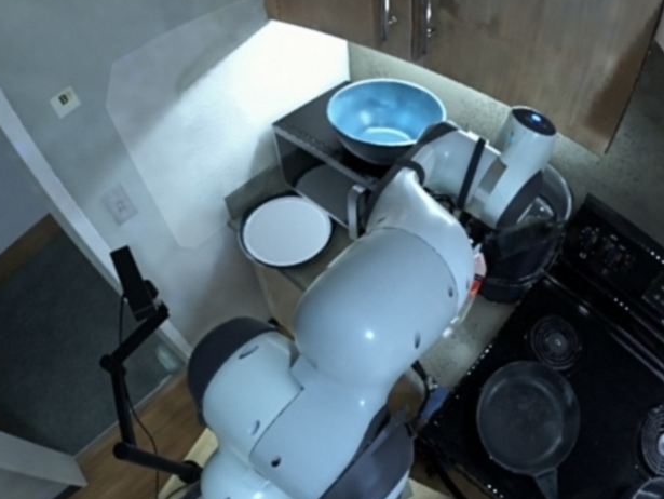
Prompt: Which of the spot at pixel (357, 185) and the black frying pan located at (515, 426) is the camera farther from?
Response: the spot at pixel (357, 185)

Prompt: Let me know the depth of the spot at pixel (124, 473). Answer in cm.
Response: 154.3 cm

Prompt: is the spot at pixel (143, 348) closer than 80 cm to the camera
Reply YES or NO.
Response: NO

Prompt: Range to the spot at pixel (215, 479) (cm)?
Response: 31.3 cm

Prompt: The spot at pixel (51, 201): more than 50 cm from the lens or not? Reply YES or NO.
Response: YES

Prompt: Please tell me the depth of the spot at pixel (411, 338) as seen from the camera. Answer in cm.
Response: 27.4 cm

